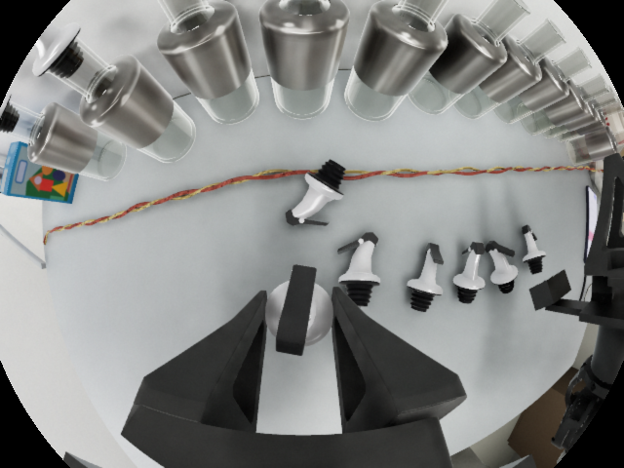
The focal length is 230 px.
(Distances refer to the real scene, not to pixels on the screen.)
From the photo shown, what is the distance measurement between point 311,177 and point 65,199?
1.007 ft

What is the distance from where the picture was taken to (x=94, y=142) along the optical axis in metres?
0.132

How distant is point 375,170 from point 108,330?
0.349m

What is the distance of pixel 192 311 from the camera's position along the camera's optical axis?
0.191 m

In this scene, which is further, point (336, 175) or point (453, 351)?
point (453, 351)

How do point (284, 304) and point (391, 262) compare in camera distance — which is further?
point (391, 262)

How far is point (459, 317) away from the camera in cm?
20.4

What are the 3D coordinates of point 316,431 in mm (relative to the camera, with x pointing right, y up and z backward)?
(5, -225, -197)

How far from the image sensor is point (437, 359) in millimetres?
203

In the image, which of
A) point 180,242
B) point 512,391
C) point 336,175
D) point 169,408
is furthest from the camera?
point 512,391

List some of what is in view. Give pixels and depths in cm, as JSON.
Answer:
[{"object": "glass bottle", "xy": [155, 123], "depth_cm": 12.5}]

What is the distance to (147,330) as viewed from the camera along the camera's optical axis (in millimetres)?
189

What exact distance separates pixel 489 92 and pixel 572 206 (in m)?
0.310

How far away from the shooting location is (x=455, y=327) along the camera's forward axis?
20.4 centimetres

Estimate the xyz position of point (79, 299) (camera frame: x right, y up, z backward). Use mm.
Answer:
(-301, -85, -183)

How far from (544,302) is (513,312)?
114 mm

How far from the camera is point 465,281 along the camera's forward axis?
0.584 ft

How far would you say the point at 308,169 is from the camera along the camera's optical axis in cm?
19.6
